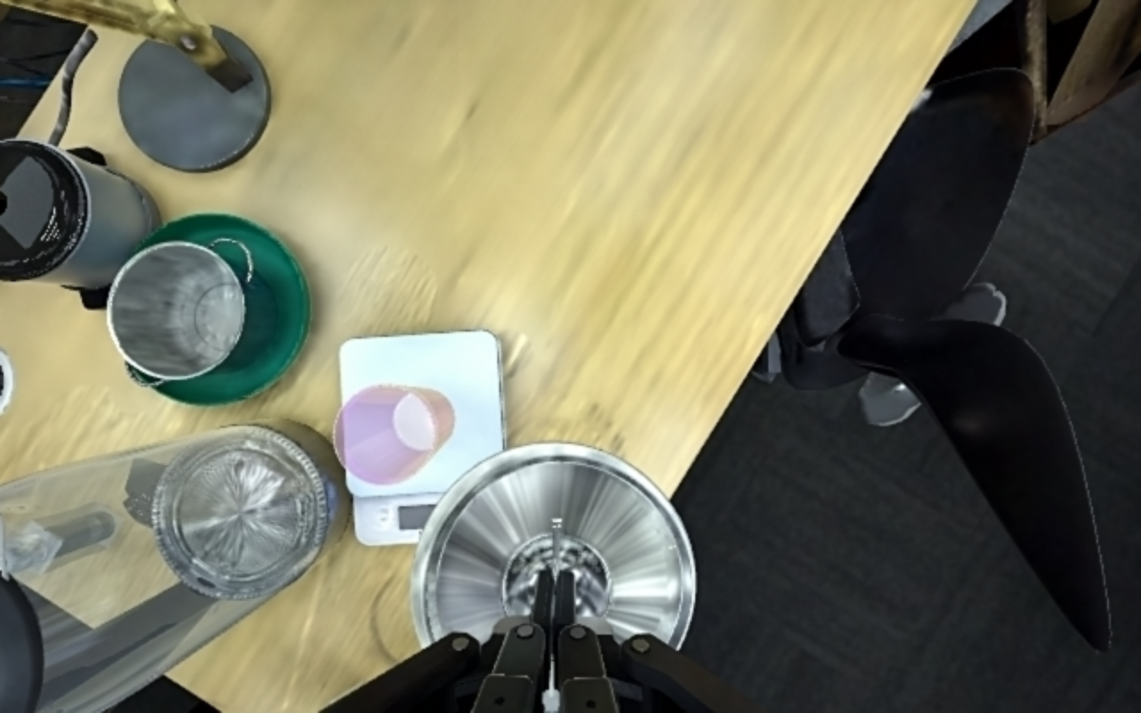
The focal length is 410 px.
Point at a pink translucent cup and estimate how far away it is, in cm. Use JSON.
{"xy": [366, 434], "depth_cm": 33.5}
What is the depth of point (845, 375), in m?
0.71
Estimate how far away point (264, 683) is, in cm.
40.3
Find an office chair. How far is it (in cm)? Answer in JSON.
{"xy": [967, 369], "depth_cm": 46.6}
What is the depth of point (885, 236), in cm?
71.0
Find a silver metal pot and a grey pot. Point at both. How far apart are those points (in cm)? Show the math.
Silver metal pot: at (163, 312), depth: about 39.5 cm
Grey pot: at (114, 232), depth: about 36.9 cm
Gap across the image: about 7.2 cm
Depth gap = 39.5 - 36.9 = 2.6 cm
Total distance = sqrt(gap across the image^2 + depth gap^2) = sqrt(7.2^2 + 2.6^2) = 7.7 cm
